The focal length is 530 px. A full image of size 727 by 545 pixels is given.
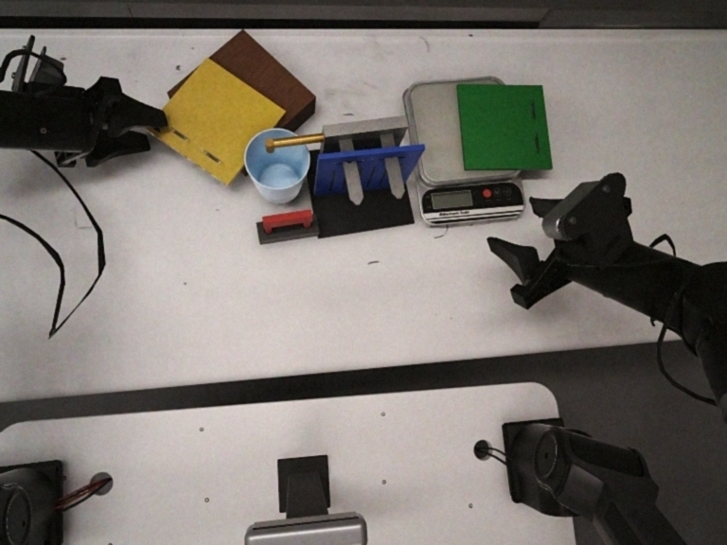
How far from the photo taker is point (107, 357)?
62.5 cm

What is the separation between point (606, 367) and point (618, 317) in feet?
2.84

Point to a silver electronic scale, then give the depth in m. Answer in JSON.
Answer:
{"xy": [461, 200], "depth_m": 0.697}

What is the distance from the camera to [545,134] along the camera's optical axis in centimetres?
70.7

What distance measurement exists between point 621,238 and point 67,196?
0.63 metres

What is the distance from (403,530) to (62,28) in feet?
2.59

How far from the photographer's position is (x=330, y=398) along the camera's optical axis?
0.66 meters

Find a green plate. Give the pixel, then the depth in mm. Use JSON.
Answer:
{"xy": [496, 131], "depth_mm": 699}

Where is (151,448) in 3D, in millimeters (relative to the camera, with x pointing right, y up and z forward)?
(-248, -207, 619)

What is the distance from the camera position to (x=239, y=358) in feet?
2.11

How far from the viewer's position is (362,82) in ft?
2.41

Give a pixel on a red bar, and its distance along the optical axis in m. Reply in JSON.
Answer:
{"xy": [271, 223], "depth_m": 0.620}

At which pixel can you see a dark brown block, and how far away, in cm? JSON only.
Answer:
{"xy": [281, 88], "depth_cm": 67.0}

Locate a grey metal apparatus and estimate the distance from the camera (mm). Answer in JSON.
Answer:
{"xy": [394, 204], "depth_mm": 701}

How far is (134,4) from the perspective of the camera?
0.68 meters

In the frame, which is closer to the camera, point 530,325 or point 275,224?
point 275,224

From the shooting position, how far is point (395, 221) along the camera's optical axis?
696mm

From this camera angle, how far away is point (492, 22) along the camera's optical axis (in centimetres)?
78.1

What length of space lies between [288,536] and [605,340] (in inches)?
20.15

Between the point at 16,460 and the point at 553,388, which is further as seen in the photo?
the point at 553,388

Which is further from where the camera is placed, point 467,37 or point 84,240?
point 467,37

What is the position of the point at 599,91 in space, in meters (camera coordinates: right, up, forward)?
(0.350, 0.269, 0.783)
